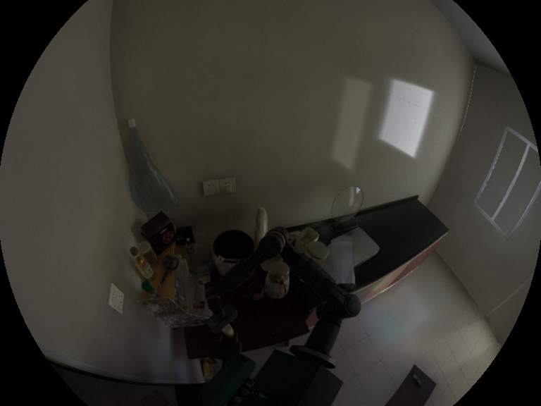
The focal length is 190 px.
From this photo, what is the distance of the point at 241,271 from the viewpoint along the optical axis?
1.680 feet

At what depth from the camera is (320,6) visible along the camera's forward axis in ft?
1.689

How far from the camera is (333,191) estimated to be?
1287 millimetres

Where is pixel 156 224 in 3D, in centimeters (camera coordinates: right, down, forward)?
(-53.1, 10.0, 76.4)

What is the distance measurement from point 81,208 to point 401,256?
1.845m

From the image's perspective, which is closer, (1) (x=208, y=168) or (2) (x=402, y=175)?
(1) (x=208, y=168)

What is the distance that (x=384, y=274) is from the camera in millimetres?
1070

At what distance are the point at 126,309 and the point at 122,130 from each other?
74.6 centimetres

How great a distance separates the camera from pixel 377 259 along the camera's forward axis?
1178mm

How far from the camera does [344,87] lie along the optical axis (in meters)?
0.827

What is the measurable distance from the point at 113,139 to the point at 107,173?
0.162 m

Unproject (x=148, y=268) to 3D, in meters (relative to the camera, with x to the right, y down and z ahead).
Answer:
(-0.529, 0.285, 0.660)

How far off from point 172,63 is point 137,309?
101.3cm

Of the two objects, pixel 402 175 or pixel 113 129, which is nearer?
pixel 113 129

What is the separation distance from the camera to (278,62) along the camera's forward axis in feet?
2.211

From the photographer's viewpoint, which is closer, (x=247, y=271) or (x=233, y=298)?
(x=247, y=271)

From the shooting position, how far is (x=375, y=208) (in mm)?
1598
